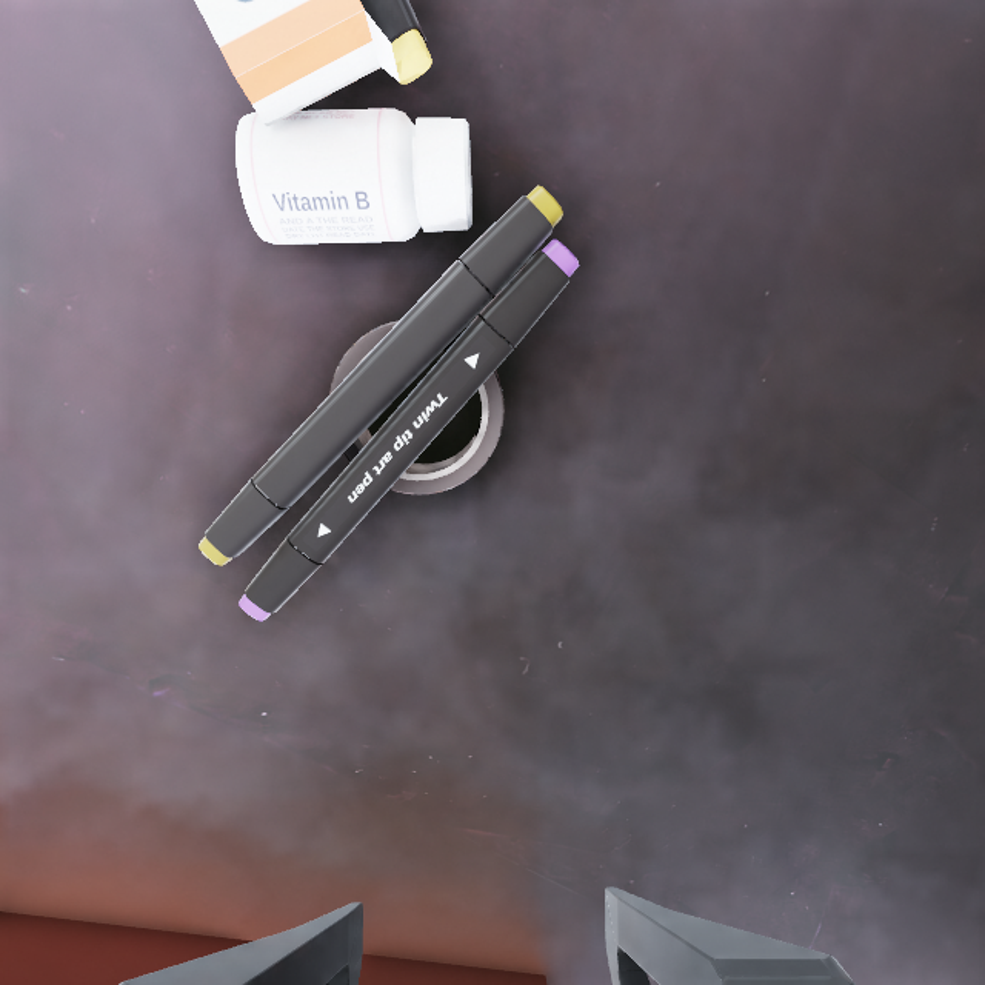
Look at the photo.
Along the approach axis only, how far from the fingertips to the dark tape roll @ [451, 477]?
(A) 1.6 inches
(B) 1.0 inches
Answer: (A) 1.6 inches
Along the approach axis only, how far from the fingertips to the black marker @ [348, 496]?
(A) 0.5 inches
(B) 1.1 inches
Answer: (B) 1.1 inches
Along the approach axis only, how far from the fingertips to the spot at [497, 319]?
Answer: 0.5 inches
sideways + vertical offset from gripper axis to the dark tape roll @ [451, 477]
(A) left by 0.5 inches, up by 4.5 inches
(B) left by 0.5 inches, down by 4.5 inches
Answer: (A) left by 0.5 inches, up by 4.5 inches
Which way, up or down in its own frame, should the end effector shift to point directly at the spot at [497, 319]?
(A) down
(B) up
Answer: (B) up
